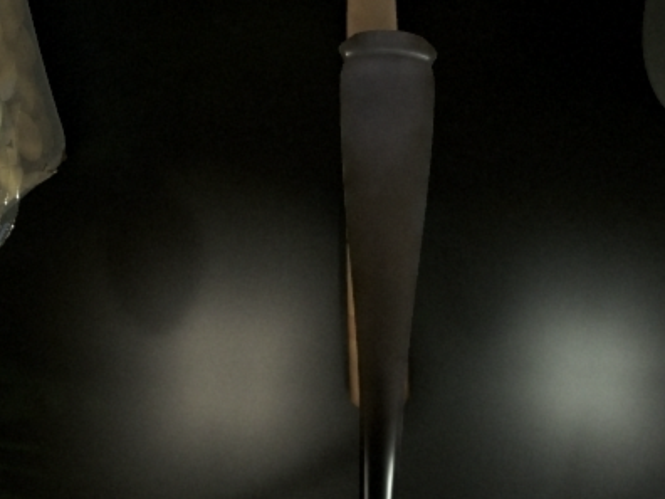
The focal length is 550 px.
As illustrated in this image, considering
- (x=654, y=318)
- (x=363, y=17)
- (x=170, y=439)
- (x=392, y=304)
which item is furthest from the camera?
(x=170, y=439)

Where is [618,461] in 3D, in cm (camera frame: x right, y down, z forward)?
(13.0, 9.9, 21.7)

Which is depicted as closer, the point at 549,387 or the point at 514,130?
the point at 514,130

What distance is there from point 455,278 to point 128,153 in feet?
0.430

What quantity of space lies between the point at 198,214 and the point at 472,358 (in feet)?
0.387

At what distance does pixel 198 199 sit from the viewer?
0.198 meters

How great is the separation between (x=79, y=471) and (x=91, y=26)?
19.8 cm

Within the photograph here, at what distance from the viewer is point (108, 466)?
0.229 meters

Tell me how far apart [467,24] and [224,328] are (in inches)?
5.70

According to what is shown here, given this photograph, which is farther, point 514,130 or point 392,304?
point 514,130

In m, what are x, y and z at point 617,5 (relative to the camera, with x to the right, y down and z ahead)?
(0.106, -0.091, 0.172)

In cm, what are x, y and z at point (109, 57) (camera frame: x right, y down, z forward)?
(-8.5, -7.1, 18.7)

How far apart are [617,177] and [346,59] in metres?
0.160

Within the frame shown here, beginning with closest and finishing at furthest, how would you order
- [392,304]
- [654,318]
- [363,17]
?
[392,304]
[363,17]
[654,318]

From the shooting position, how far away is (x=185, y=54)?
0.185 meters

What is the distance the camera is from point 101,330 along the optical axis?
0.212m

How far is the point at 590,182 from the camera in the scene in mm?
189

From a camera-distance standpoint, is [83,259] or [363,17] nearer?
[363,17]

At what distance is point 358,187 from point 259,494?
20.1 cm

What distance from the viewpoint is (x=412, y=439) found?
8.53 inches

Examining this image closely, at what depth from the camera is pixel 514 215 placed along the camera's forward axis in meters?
0.193

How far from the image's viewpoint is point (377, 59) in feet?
0.220

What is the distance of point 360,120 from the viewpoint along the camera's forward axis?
6.8cm
